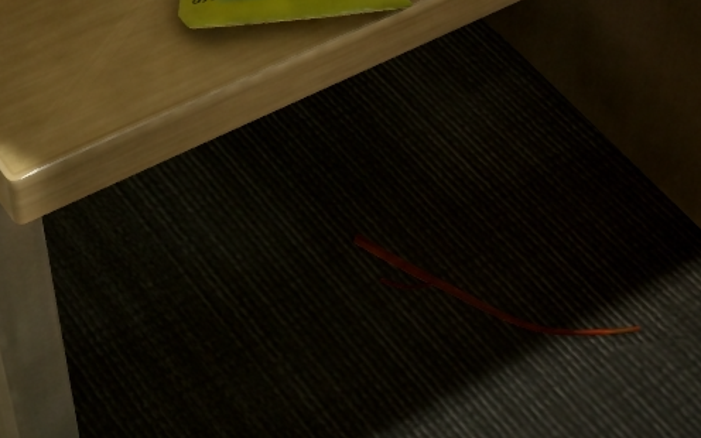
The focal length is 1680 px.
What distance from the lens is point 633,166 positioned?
172.3 centimetres

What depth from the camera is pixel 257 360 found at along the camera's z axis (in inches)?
60.94

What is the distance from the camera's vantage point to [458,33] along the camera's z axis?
1.85 metres

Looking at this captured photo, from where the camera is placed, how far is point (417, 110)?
1772 mm

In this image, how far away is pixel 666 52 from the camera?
5.244 ft

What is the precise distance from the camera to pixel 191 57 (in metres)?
0.70

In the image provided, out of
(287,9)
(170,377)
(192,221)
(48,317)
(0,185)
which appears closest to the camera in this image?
(0,185)

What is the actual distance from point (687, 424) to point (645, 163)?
12.10 inches

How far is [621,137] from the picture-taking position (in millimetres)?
1724

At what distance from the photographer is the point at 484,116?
1.77 metres

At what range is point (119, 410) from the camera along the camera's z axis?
1508 mm

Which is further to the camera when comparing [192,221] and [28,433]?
[192,221]

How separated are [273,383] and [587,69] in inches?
18.79

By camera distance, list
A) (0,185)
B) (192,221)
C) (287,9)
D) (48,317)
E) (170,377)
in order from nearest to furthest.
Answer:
(0,185)
(287,9)
(48,317)
(170,377)
(192,221)

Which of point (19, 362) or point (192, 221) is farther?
point (192, 221)

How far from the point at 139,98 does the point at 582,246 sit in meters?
1.02

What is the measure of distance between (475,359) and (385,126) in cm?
31.3

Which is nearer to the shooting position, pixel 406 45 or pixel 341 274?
pixel 406 45

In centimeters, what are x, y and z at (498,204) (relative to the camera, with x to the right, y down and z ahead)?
(14.7, -1.5, 168.5)

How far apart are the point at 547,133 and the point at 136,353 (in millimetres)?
498

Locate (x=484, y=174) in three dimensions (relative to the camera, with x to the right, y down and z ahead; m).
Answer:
(0.135, -0.045, 1.712)

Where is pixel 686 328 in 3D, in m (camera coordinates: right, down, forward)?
(0.313, 0.102, 1.583)

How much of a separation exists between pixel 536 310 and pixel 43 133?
979 mm
